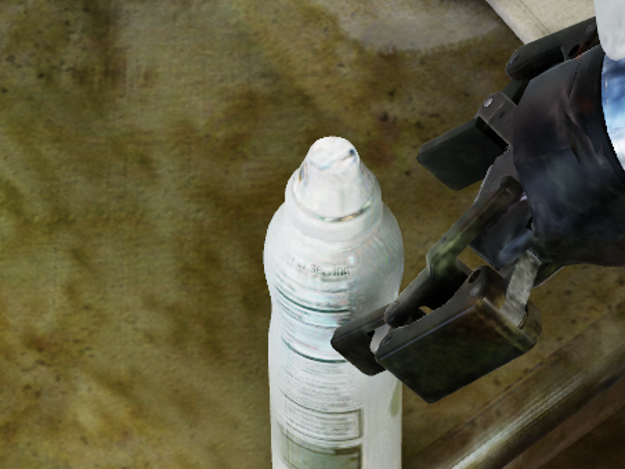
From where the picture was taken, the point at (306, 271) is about one hundred fifty-three centimetres away.
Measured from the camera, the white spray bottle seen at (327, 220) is one hundred fifty-one centimetres away.
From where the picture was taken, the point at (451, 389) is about one hundred forty-five centimetres away.
